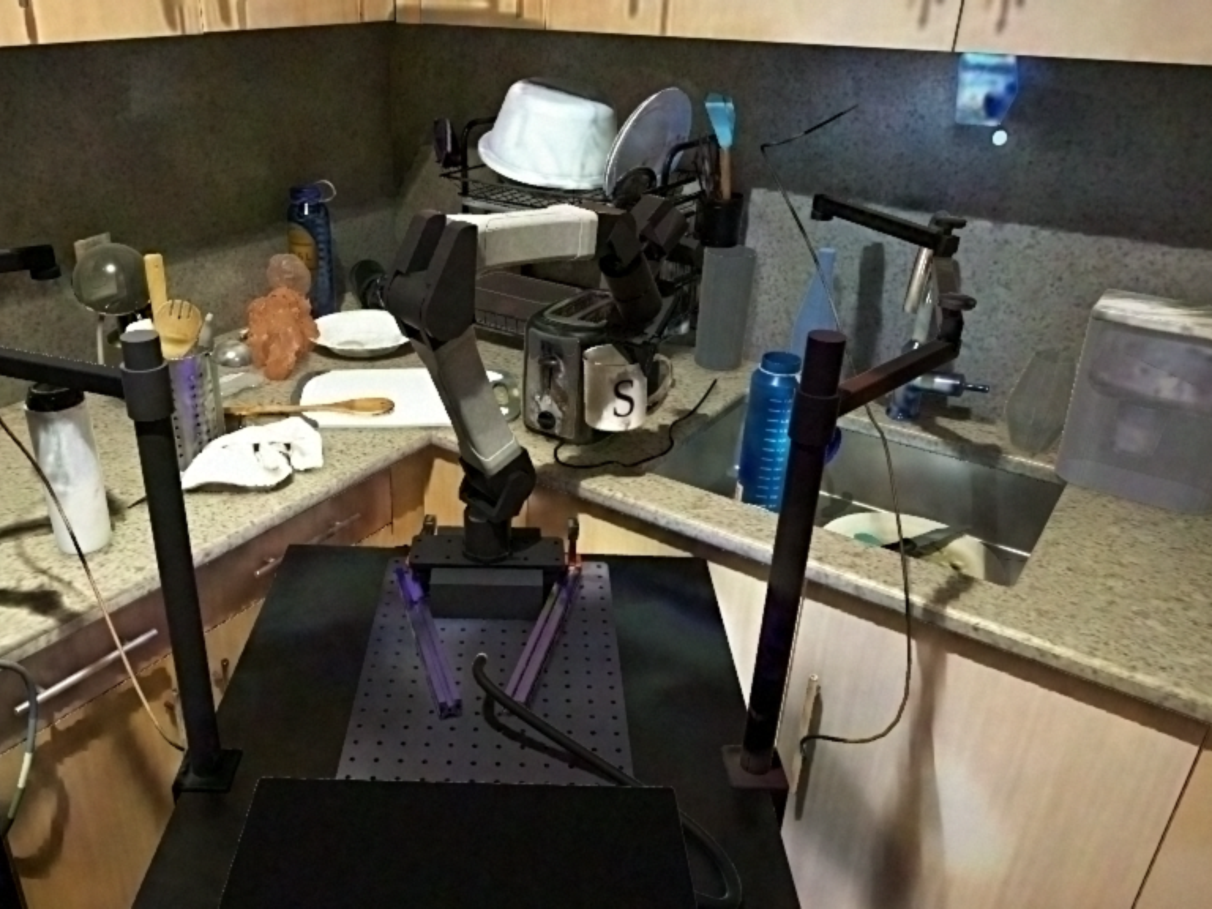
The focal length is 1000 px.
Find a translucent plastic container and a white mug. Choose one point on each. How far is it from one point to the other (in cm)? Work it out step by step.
Translucent plastic container: at (1209, 368), depth ≈ 130.8 cm
White mug: at (608, 398), depth ≈ 137.6 cm
Offset across the image ≈ 78.2 cm
Depth offset = 137.6 - 130.8 = 6.8 cm
Straight-line distance = sqrt(offset across the image^2 + depth offset^2) = sqrt(78.2^2 + 6.8^2) = 78.5 cm
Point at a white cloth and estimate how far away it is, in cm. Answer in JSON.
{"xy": [231, 472], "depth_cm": 140.9}
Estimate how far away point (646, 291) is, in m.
1.257
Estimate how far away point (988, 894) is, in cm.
131.7
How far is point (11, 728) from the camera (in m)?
1.185
